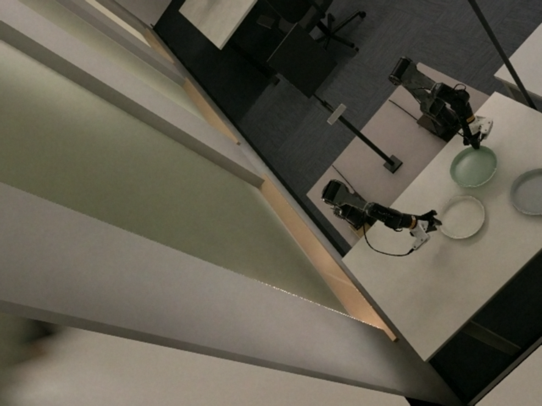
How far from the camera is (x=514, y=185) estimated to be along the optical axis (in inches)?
66.81

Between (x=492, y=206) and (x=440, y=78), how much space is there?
2.545 ft

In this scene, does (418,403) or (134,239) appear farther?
(418,403)

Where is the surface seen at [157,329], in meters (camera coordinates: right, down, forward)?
(-0.259, 0.290, 1.029)

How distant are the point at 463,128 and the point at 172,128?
1750 millimetres

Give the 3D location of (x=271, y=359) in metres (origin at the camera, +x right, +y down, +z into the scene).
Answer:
(0.001, 0.441, 1.268)

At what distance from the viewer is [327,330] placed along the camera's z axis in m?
1.737

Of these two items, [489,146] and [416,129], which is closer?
[489,146]

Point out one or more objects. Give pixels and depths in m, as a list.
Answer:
- off-white shallow dish (463, 212): 1.802 m
- green shallow dish (483, 167): 1.786 m

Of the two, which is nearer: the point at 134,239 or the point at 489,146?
the point at 134,239

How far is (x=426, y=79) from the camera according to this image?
1.717 meters

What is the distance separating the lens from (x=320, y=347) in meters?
1.563

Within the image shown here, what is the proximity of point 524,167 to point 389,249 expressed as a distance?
62.1 cm

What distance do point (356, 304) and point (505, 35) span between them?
1.960 meters

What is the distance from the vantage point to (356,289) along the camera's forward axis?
96.90 inches

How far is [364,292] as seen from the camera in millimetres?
2631

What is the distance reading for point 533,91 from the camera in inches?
70.72

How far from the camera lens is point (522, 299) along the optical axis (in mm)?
2212
